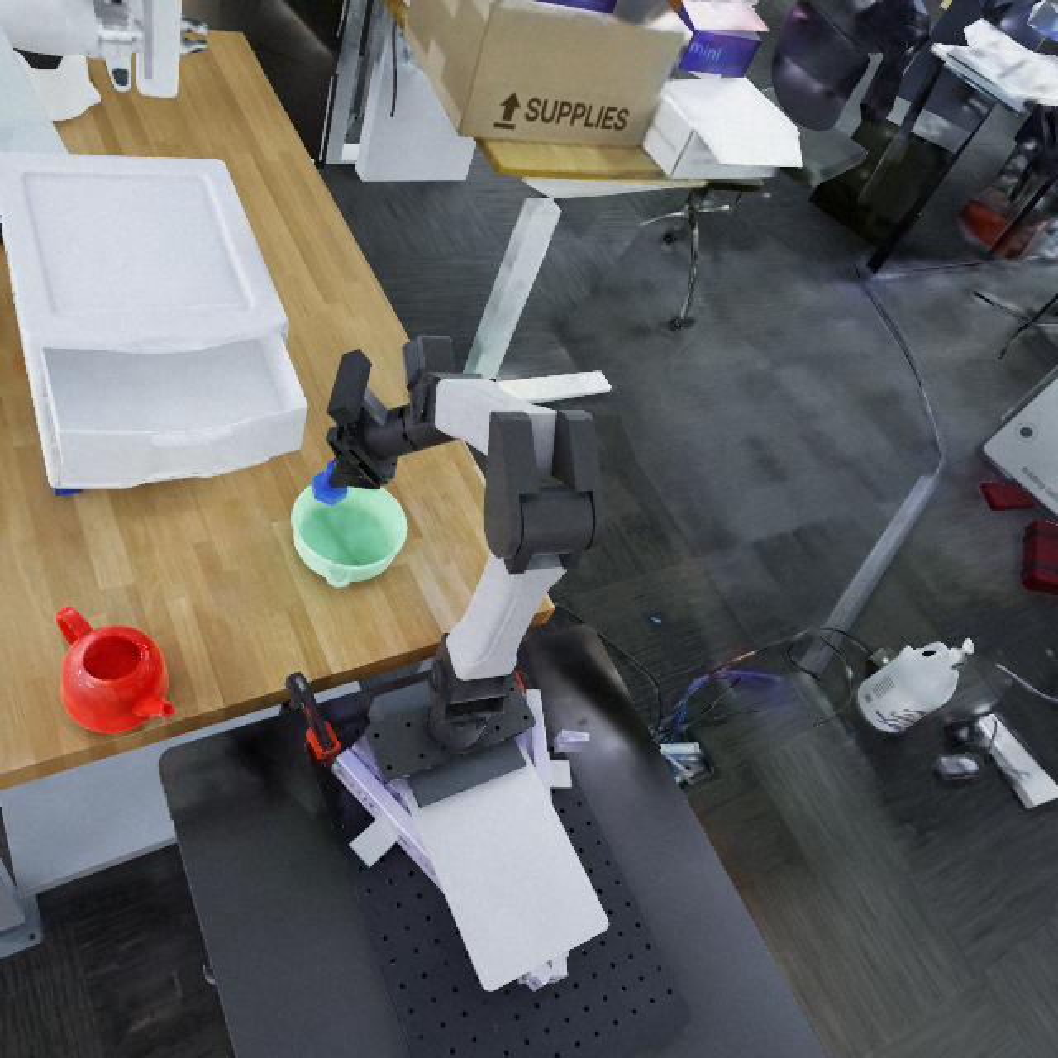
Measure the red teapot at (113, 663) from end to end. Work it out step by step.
True size ≈ 12.0 cm
Edge pixels: (111, 625), (119, 732)
Size in pixels = √((119 − 111)² + (732 − 625)²) = 107 px
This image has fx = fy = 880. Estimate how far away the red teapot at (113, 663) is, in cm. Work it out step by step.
Distance = focal length × true size / size in pixels = 880 × 12.0 / 107 = 98.7 cm
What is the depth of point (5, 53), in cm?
114.2
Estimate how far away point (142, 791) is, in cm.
152.9
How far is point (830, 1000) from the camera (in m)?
1.822
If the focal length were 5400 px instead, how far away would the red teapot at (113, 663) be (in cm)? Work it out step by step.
Distance = focal length × true size / size in pixels = 5400 × 12.0 / 107 = 605.6 cm
